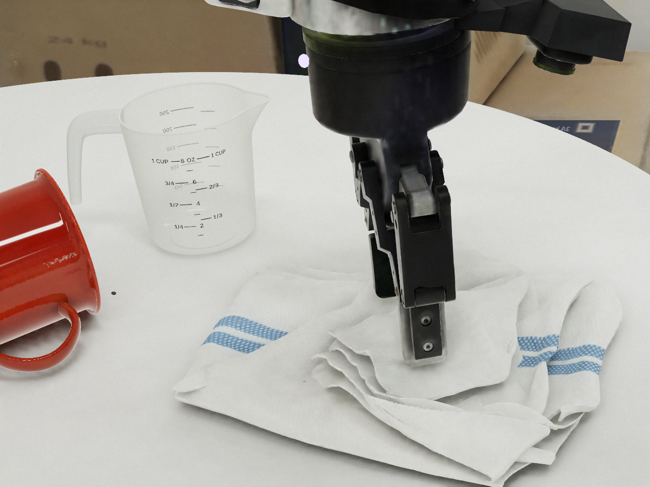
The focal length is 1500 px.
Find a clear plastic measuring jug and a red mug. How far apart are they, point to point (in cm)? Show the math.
Clear plastic measuring jug: pixel (210, 169), depth ~ 89.1 cm
Red mug: pixel (33, 212), depth ~ 81.9 cm
Offset in the image plane ~ 9.5 cm
Depth offset = 89.1 - 81.9 = 7.2 cm
Distance = sqrt(offset in the image plane**2 + depth offset**2) = sqrt(9.5**2 + 7.2**2) = 11.9 cm
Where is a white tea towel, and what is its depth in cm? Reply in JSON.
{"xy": [319, 364], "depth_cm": 77.1}
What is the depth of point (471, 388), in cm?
72.9
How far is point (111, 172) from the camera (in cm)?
105.2
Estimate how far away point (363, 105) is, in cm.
67.8
